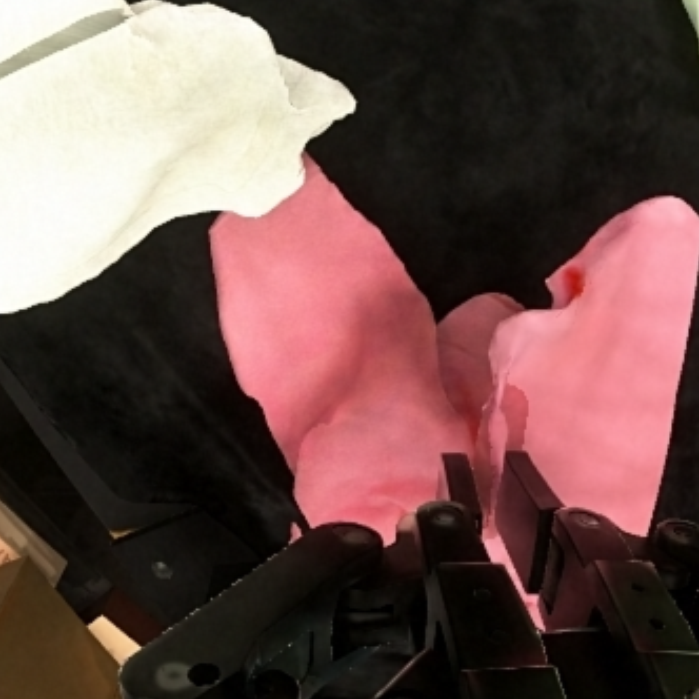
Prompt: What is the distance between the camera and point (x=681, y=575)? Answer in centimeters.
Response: Approximately 11.1 cm.

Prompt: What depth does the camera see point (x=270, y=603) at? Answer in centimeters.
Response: Approximately 9.7 cm.

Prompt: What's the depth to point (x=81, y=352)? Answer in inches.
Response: Approximately 8.4 in.

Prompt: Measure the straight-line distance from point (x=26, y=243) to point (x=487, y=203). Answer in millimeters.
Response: Approximately 137 mm.

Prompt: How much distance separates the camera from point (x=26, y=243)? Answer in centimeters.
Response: Approximately 15.7 cm.

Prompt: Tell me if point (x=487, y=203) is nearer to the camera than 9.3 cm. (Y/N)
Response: N.

